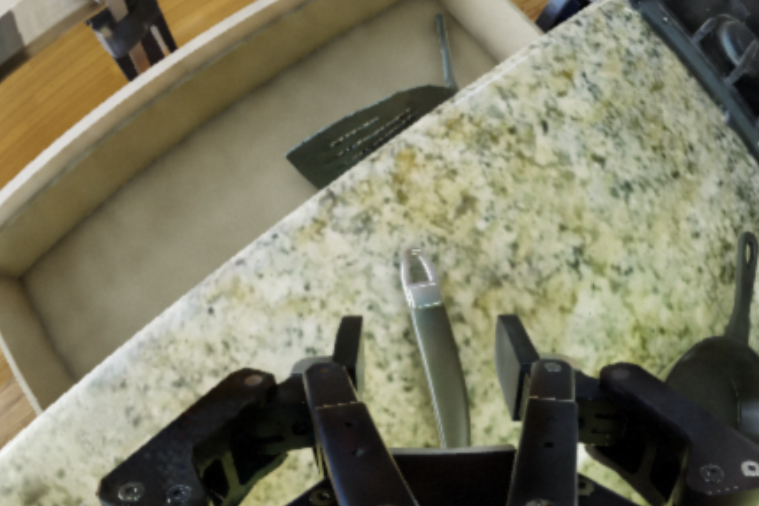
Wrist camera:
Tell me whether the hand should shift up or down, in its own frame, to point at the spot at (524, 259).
down
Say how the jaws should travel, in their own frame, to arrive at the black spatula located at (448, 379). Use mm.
19 millimetres right, then 79 millimetres down, then 97 millimetres forward
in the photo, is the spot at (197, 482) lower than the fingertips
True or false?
true
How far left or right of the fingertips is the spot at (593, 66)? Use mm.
163 millimetres right
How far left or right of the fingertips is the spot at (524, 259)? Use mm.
78 millimetres right
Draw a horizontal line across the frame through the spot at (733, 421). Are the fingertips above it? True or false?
true
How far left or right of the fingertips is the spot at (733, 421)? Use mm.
285 millimetres right
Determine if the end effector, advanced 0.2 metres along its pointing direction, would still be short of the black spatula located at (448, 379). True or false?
false
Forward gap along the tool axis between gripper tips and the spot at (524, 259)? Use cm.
15.8 centimetres
